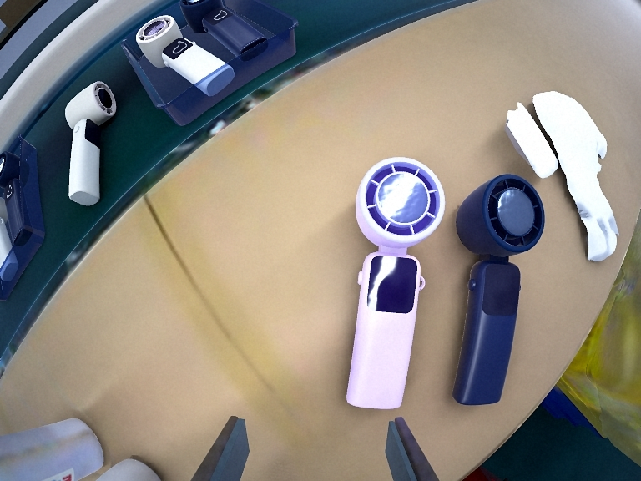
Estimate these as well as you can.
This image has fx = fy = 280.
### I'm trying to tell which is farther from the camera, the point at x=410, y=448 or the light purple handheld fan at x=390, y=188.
The light purple handheld fan at x=390, y=188.

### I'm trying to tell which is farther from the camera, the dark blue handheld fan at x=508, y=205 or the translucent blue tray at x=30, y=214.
The translucent blue tray.

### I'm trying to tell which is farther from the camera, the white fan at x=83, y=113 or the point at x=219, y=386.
The white fan at x=83, y=113.

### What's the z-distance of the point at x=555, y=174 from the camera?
About 21.9 centimetres.

